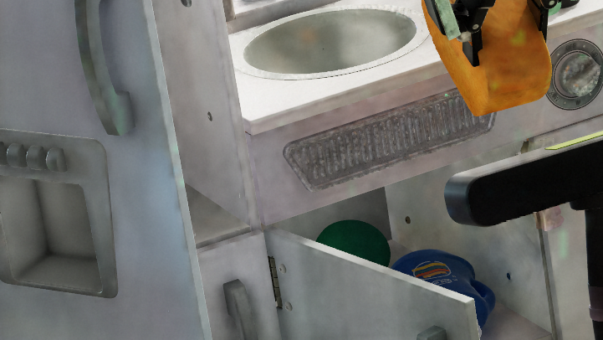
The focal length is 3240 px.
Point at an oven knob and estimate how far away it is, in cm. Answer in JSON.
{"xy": [580, 76], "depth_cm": 259.0}
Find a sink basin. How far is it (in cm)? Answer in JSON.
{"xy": [375, 43], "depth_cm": 267.5}
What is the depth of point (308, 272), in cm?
247.7
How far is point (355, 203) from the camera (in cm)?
287.7
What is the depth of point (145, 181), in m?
2.23
